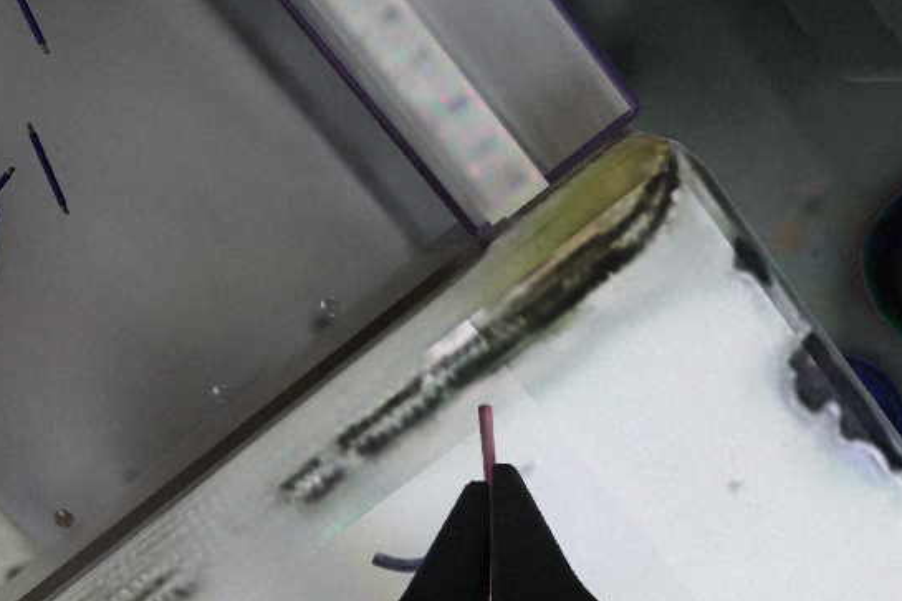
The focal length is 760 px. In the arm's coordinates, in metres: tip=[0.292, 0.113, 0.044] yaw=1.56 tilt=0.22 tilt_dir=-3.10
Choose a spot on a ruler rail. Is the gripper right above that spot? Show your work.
Ruler rail: at (429, 38)
Spot straight below the gripper: (493, 429)
Error right in the picture ~ -0.013 m
Error up in the picture ~ 0.068 m
Picture right, in the arm's axes = (cos(yaw), sin(yaw)) = (cos(1.56), sin(1.56)) = (0.011, 1.000)
Picture up, in the arm's axes = (-sin(yaw), cos(yaw)) = (-1.000, 0.011)
Move = error right * picture right + error up * picture up = -0.013 * (0.011, 1.000) + 0.068 * (-1.000, 0.011) = (-0.068, -0.012) m
Target = tip + move = (0.292, 0.113) + (-0.068, -0.012) = (0.224, 0.101) m
Distance to move = sqrt((-0.068)**2 + (-0.012)**2) = 0.069 m
Lined up (within 0.02 m)? 0.069 >= 0.02, so no
